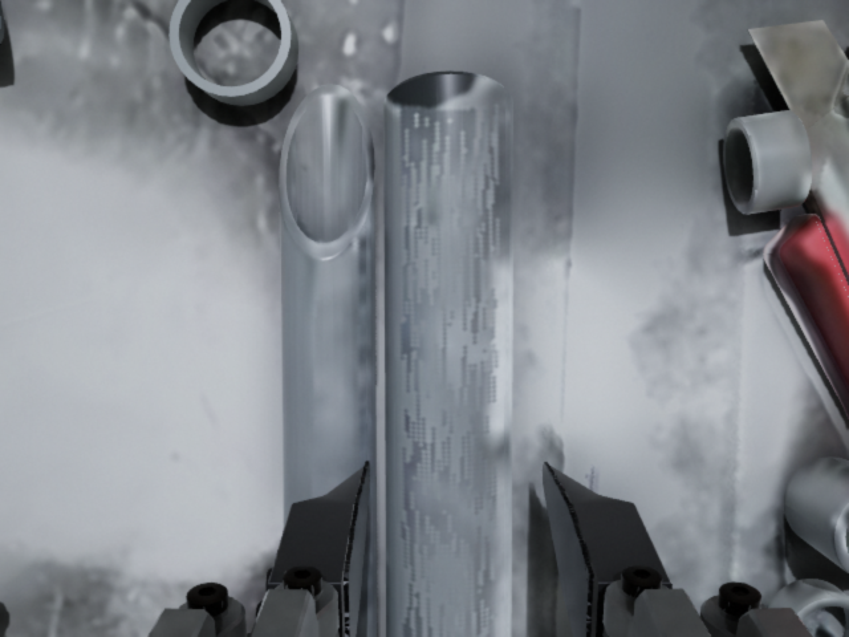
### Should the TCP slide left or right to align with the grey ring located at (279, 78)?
The answer is left.

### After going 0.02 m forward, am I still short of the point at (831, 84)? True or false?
true

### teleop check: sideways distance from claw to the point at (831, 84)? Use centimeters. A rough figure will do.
Maybe 9 cm to the right.

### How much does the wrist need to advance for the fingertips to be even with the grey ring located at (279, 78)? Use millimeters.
Roughly 34 mm.

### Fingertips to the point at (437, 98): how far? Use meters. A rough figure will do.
Around 0.08 m to the point at (437, 98).

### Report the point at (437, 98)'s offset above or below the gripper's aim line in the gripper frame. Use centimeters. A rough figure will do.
It's 8 cm up.

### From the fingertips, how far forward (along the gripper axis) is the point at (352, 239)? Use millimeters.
About 16 mm along the axis.

